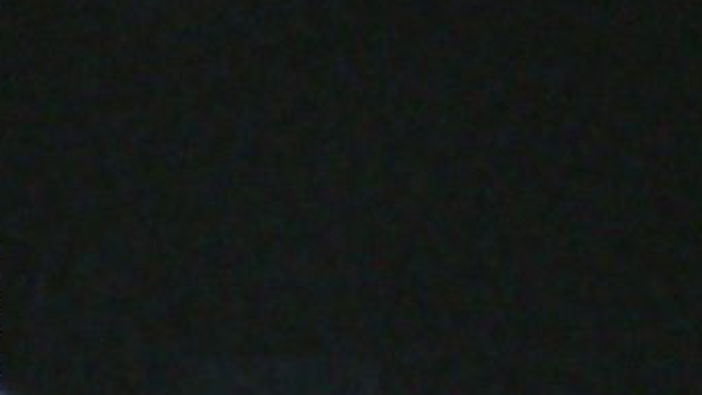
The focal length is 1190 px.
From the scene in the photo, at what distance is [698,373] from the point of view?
8.6cm

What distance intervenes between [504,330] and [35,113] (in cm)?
3.7

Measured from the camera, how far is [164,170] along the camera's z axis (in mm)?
87

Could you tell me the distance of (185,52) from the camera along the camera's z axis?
3.33 inches

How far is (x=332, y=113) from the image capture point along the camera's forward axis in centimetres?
8.4

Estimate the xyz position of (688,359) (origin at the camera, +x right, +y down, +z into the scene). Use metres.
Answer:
(0.025, 0.012, 0.086)

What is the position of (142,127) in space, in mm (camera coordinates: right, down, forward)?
(-15, -5, 86)

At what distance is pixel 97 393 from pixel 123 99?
0.88 inches

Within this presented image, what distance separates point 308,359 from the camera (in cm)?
8.9

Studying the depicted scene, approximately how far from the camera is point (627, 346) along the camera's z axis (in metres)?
0.086

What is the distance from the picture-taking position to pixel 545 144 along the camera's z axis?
0.083 meters

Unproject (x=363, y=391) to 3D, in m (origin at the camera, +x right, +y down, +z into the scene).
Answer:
(0.001, 0.014, 0.089)

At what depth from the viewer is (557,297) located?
3.38 inches

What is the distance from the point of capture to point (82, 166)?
87mm
